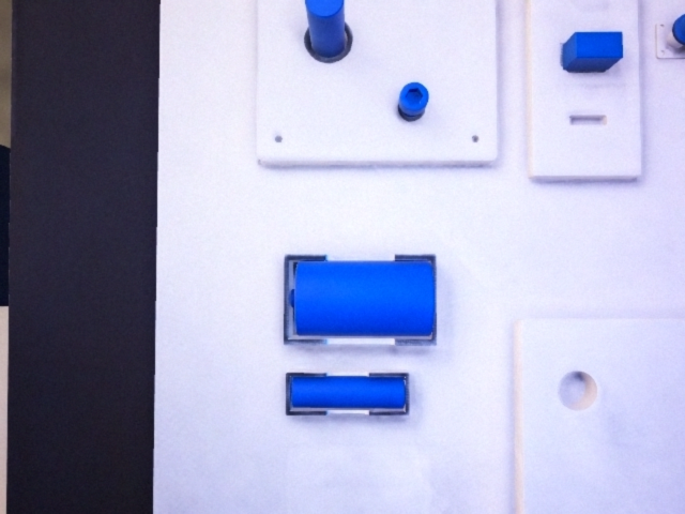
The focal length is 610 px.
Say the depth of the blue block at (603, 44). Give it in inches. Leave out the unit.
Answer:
10.4
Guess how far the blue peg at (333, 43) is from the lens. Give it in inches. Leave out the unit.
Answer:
10.6
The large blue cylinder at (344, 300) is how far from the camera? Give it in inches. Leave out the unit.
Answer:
10.0
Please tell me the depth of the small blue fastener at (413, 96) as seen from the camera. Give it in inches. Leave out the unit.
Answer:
10.5
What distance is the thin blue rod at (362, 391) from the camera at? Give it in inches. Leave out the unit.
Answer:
10.6
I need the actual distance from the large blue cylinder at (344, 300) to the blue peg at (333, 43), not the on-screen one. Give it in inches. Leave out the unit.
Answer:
4.4
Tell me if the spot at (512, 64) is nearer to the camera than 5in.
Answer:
No.
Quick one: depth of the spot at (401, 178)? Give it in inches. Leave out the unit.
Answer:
11.4
